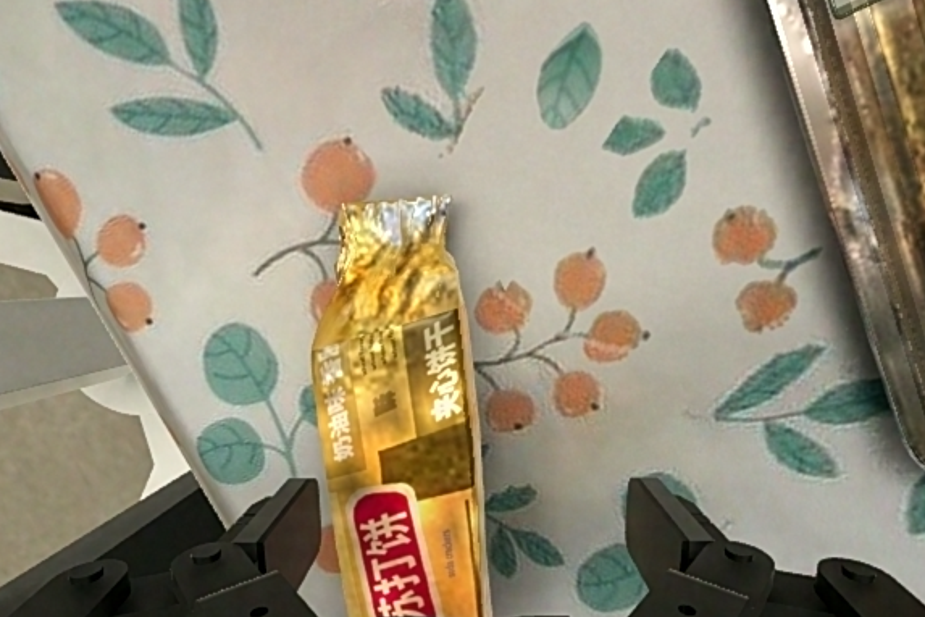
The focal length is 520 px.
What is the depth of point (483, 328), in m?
0.215
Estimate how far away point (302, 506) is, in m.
0.130
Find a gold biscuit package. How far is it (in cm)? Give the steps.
Pixel: (396, 496)
Endpoints: (318, 423), (477, 406)
Span in the image = √((477 - 318)² + (423 - 406)²) = 160 px
True span ≈ 5.7 cm
Depth = focal length · true span / span in the image = 520 · 5.7 / 160 = 18.5 cm
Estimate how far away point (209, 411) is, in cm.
22.9
